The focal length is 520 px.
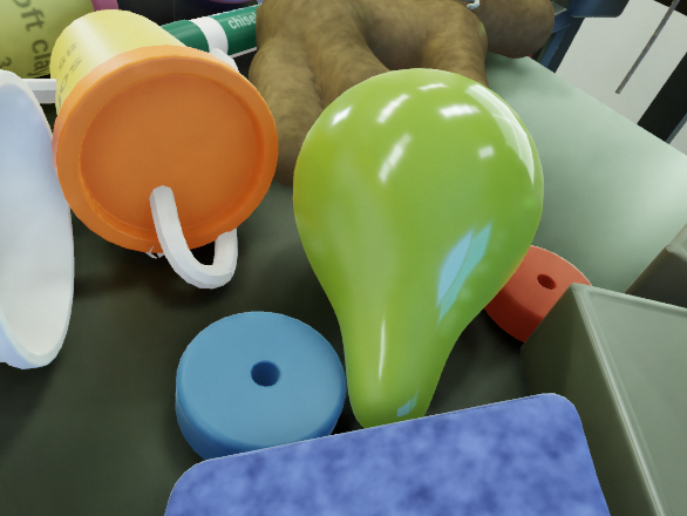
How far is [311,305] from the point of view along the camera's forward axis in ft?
0.443

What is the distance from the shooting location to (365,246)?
0.337 ft

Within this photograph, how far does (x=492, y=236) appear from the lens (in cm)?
10.3

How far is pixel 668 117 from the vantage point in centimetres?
119.1

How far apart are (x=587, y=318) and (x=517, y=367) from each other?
29 millimetres

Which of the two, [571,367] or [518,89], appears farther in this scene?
[518,89]

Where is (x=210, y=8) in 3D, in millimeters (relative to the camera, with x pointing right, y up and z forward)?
(-66, 123, 263)

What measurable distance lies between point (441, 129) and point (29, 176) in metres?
0.089

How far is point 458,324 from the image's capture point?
106 millimetres

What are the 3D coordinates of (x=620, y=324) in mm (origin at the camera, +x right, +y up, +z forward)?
(64, -15, 116)

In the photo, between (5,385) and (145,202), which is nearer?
(5,385)

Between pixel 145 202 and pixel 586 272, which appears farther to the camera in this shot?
pixel 586 272

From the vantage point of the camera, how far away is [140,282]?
0.418 feet

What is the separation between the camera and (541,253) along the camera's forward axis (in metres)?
0.158

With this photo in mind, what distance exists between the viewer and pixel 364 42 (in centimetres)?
19.6

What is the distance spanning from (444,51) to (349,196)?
0.453 ft

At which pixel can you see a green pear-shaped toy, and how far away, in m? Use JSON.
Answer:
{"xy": [392, 149], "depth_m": 0.101}

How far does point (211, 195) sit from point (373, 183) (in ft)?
0.170
